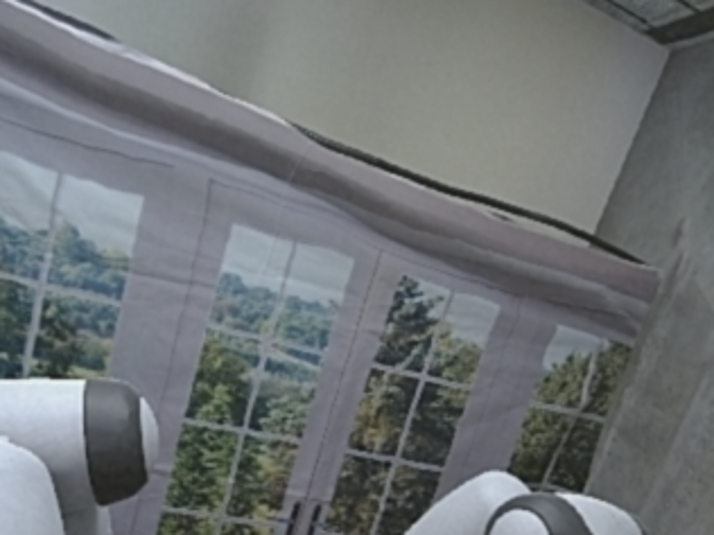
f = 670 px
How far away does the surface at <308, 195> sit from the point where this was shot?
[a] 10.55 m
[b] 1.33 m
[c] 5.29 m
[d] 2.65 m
b
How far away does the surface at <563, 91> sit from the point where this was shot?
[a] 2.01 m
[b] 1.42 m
a
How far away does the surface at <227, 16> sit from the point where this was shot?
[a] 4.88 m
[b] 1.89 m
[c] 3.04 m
b
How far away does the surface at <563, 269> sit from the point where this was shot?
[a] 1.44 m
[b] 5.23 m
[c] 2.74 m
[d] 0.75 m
a
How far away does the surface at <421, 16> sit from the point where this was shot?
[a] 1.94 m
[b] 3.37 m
a
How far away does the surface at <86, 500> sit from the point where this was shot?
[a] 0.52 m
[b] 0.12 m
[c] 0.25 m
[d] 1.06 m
a
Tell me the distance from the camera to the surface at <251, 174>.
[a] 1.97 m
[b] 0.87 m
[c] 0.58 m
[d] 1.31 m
d
